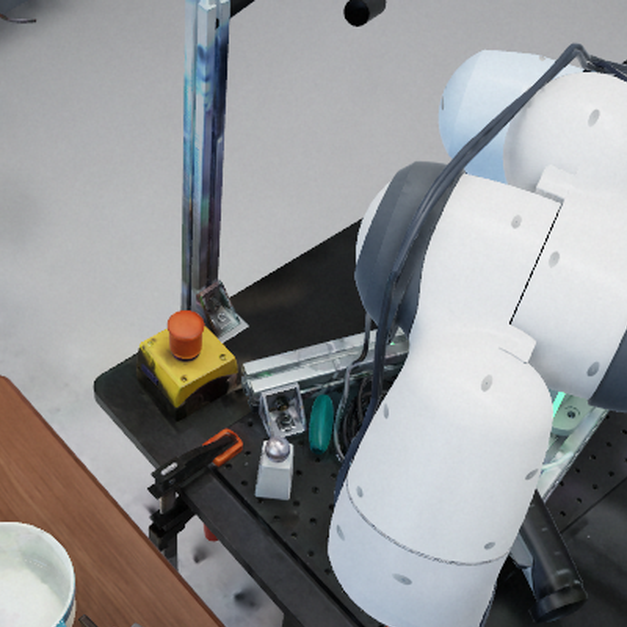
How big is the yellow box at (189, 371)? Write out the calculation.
Actual span ≈ 9.2 cm
Edge pixels: (157, 334), (213, 400)
Span in pixels = √((213 - 157)² + (400 - 334)²) = 87 px
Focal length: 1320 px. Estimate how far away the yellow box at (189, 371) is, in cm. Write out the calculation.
Depth = focal length × actual span / span in pixels = 1320 × 9.2 / 87 = 139.6 cm
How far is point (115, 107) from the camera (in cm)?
264.6
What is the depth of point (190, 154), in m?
1.29
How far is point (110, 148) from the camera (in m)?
2.58
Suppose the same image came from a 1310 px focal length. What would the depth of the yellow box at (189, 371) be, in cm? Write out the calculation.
Depth = focal length × actual span / span in pixels = 1310 × 9.2 / 87 = 138.5 cm
